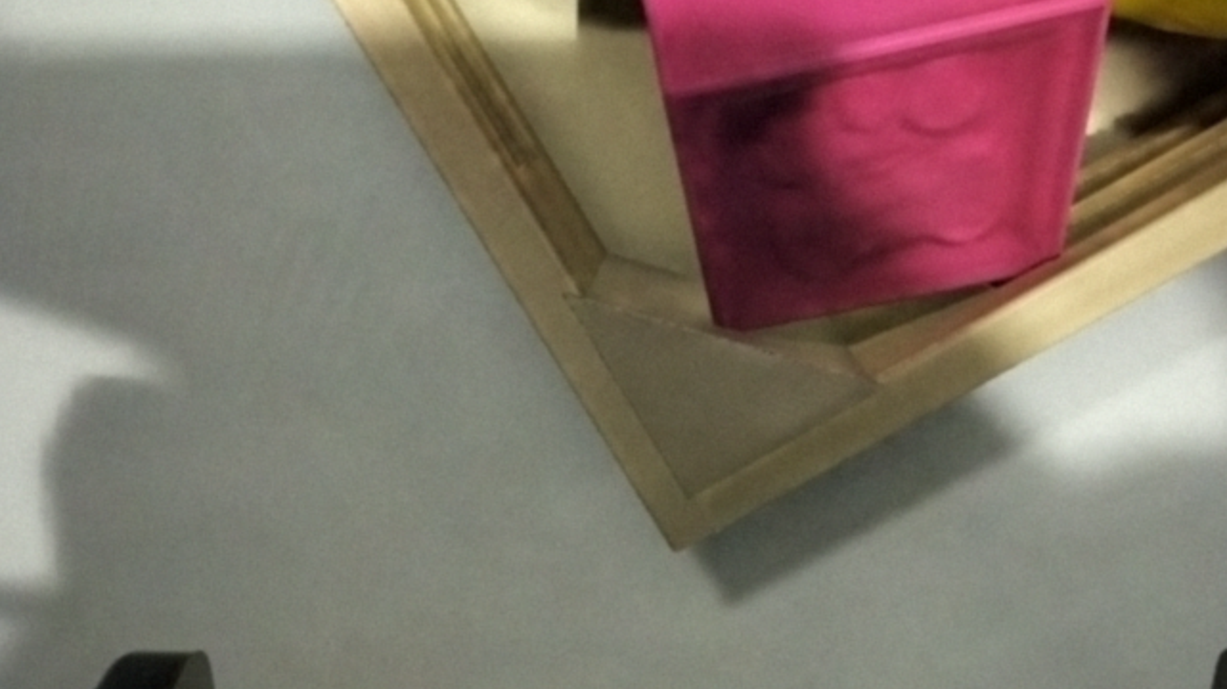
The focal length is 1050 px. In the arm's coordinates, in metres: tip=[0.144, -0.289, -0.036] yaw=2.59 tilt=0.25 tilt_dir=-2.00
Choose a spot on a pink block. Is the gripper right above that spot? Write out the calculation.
Pink block: at (914, 52)
Going straight down, the gripper lands at: (699, 446)
Error right in the image ≈ 0.025 m
Error up in the image ≈ 0.057 m
Image right, in the arm's axes = (cos(yaw), sin(yaw)) = (cos(2.59), sin(2.59)) = (-0.852, 0.524)
Image up, in the arm's axes = (-sin(yaw), cos(yaw)) = (-0.524, -0.852)
Move = error right × image right + error up × image up = 0.025 × (-0.852, 0.524) + 0.057 × (-0.524, -0.852) = (-0.051, -0.035) m
Goal = tip + move = (0.144, -0.289) + (-0.051, -0.035) = (0.093, -0.324) m
Length of the move = √((-0.051)² + (-0.035)²) = 0.062 m
Lined up (within 0.02 m)? 0.062 ≥ 0.02, so no
